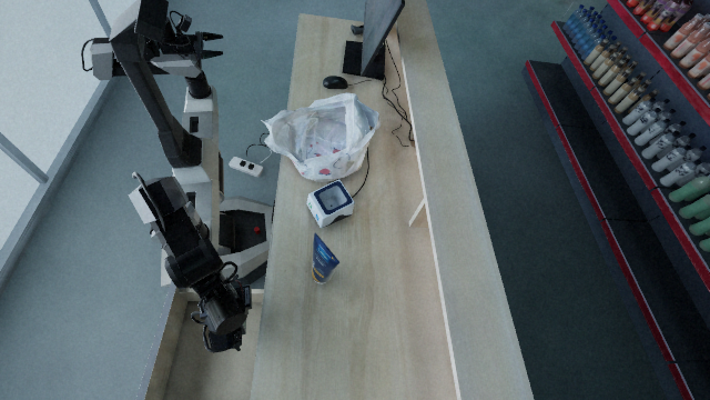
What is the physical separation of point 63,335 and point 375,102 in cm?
183.0

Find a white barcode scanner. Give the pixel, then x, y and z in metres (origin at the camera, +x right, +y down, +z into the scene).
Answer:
(333,207), at (-0.062, 0.021, 0.946)

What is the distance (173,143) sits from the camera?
1093 mm

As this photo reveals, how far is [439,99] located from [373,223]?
1.536 feet

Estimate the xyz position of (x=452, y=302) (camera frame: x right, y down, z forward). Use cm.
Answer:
(21.3, 22.6, 72.3)

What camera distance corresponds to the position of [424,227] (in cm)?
102.5

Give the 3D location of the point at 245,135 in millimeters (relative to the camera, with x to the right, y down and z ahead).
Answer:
(-796, -473, 2395)

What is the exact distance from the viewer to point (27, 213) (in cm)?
178.1

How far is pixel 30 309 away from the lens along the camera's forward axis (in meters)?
1.618

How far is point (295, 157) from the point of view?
1.063 m

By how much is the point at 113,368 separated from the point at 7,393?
0.407 meters

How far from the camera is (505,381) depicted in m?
0.652

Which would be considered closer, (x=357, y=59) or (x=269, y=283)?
(x=269, y=283)

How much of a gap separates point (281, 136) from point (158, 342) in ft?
2.147

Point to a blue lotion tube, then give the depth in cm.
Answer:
[321,270], 80.2 cm

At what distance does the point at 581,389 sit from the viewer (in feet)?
5.933

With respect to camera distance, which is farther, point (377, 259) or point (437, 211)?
point (377, 259)

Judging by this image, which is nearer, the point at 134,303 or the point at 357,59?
the point at 357,59

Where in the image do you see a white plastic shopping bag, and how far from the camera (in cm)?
[334,146], 114.5 cm

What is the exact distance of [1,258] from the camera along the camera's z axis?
1.647 m
